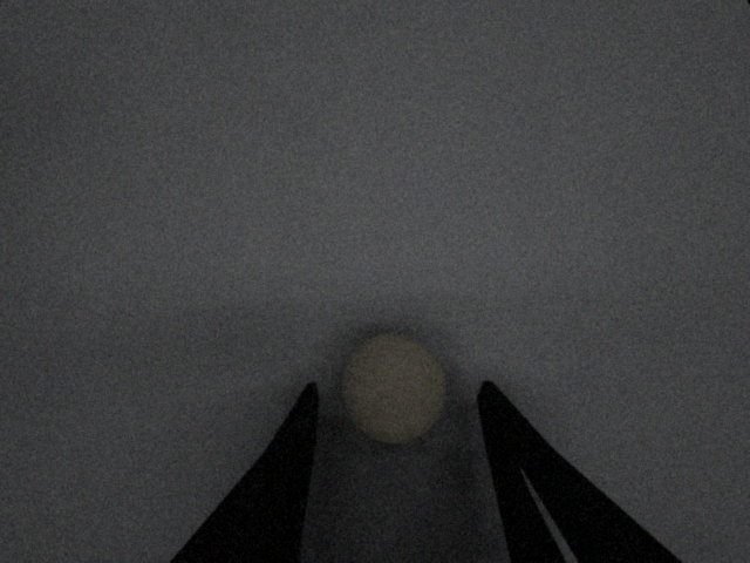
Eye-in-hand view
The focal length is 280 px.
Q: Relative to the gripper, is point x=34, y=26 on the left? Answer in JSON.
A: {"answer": true}
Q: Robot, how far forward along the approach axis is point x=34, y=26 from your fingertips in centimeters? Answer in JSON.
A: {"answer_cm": 16.8}
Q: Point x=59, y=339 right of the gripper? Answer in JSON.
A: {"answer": false}
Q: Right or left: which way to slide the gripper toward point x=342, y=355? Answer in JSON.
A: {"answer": "left"}
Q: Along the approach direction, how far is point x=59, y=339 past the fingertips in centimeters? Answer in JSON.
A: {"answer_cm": 2.3}
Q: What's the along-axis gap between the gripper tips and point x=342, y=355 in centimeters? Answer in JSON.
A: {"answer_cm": 1.8}
